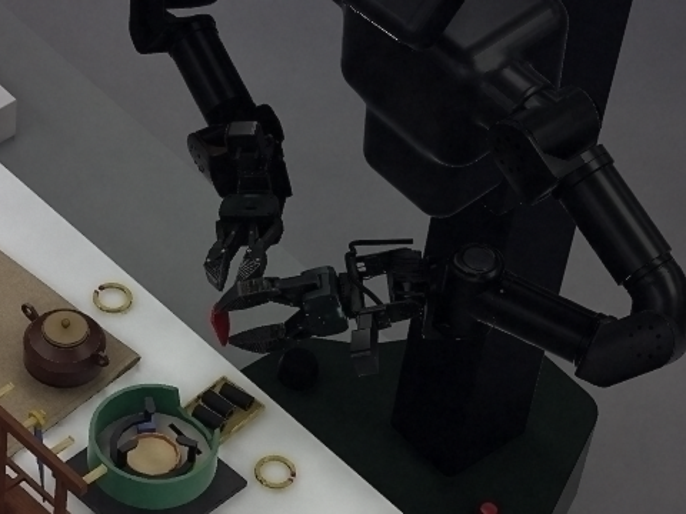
I'd like the distance from the camera to the charcoal at (220,401). No need to be exact. Reply in plain English. It's roughly 13 feet from the lens.
How far does the red plate at (219,321) lie from the point of view of this shot? No need to be exact. Reply in plain English. The camera is 13 feet from the red plate at (219,321).
Depth reading at the surface at (175,167)? No need to be exact. Reply in plain English. It's roughly 18 feet from the lens.
Give an estimate of the distance between the red plate at (219,321) and the tray at (257,409). No need to be exact. Reply in plain English. Looks like 1 foot.
How far is the surface at (326,496) from the trivet at (123,450)? No need to be exact. Reply in plain English. About 1 foot, straight-line.
Distance of the tray at (257,409) from the lens? No need to be exact. Reply in plain English. Somewhere near 13 feet.
From this vantage point, how far off is the surface at (162,376)? No need to be exact. Reply in plain English. Close to 14 feet.
